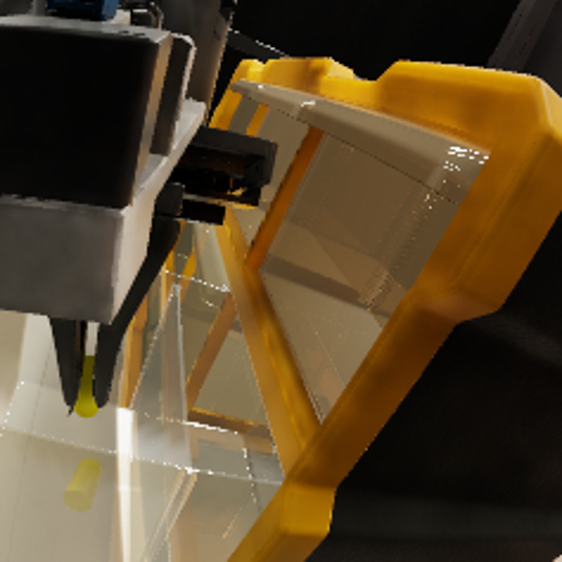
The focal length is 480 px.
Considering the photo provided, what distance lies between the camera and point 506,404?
0.361 ft

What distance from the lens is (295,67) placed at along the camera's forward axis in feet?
0.74

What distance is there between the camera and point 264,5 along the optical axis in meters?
1.40

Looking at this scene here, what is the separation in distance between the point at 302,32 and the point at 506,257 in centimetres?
162.1

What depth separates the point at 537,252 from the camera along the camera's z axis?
80 mm

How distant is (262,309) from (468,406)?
93 mm

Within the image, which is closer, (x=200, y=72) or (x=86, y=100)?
(x=86, y=100)

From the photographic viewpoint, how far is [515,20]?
4.439ft

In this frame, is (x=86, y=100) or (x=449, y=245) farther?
(x=449, y=245)

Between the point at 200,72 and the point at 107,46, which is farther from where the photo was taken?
the point at 200,72

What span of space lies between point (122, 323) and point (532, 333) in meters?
0.12

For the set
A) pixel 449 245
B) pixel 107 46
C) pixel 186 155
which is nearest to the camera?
pixel 107 46

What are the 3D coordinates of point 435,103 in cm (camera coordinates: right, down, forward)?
(3.5, -4.2, 10.3)

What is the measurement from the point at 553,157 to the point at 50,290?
3.34 inches

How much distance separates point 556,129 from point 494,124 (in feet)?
0.05

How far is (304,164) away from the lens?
8.00 inches

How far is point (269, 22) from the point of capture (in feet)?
4.67

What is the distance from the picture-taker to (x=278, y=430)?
13.0 cm

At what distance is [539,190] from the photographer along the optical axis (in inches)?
2.90

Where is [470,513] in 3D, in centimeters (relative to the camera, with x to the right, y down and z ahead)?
(6.0, 7.1, 12.8)

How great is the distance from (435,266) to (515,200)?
1.9cm

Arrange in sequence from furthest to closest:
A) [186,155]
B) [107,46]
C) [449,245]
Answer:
1. [186,155]
2. [449,245]
3. [107,46]

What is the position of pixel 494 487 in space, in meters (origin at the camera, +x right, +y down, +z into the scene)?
(0.067, 0.062, 0.128)
